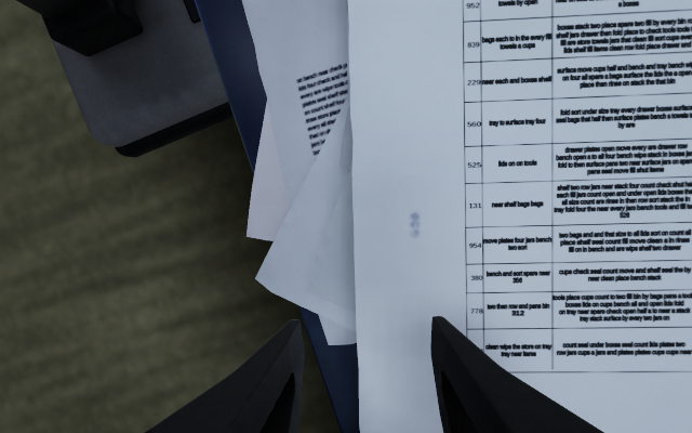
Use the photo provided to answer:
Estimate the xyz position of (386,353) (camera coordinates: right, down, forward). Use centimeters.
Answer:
(1.7, 5.8, 15.8)

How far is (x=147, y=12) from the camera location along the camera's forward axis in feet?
2.316

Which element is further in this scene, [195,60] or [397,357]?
[195,60]

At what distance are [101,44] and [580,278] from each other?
2.773ft

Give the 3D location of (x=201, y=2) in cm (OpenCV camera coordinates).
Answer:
(-6.3, -9.3, 16.2)

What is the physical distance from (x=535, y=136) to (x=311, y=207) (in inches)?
3.80

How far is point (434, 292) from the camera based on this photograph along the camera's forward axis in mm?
155

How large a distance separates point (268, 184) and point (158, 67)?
0.690m

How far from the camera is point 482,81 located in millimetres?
150

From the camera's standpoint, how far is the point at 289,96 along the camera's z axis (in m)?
0.161

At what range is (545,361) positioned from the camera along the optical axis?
0.506 feet

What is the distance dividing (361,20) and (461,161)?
2.77 inches

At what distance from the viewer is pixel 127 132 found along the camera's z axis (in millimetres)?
738

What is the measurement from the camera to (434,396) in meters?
0.158

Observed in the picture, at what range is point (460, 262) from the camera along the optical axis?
0.154 m

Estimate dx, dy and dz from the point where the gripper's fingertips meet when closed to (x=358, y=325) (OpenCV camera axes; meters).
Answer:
(-0.001, 0.011, 0.047)

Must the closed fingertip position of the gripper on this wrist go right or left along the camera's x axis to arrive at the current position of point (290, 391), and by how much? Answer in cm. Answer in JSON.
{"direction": "left", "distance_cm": 2.1}

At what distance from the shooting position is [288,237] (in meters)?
0.164

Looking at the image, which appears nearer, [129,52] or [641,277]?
[641,277]

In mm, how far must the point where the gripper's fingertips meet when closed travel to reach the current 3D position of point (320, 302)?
57

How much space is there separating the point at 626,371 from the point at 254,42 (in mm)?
208

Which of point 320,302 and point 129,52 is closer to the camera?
point 320,302

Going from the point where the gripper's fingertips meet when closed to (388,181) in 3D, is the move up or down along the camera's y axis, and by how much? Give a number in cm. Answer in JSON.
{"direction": "up", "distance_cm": 5.0}

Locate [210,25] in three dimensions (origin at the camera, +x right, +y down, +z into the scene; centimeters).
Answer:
(-5.9, -8.3, 16.2)

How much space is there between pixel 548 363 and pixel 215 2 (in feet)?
0.685
